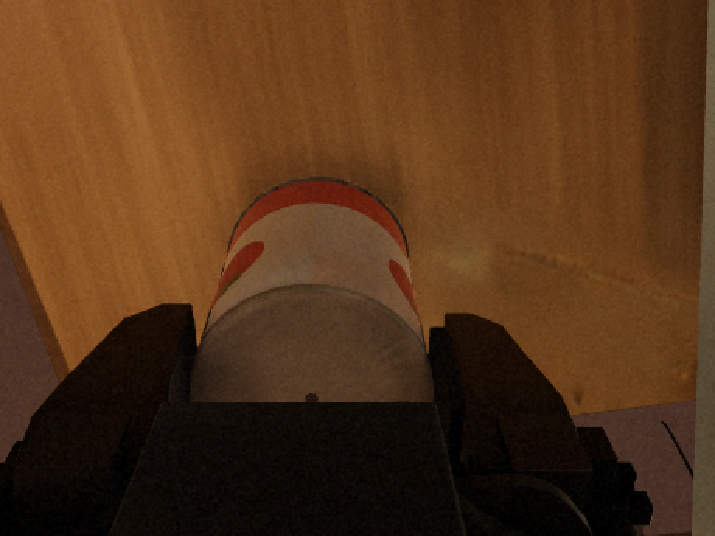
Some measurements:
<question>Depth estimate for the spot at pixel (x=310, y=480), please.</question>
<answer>~69 millimeters</answer>
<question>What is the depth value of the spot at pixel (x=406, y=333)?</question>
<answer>~139 millimeters</answer>
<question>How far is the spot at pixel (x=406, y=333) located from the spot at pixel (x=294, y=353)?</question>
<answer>~20 millimeters</answer>
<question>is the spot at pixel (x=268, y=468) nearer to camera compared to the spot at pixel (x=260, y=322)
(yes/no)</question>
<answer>yes</answer>
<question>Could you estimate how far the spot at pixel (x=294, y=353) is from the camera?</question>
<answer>~140 millimeters</answer>
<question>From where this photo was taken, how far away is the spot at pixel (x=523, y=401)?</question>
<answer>~125 millimeters</answer>
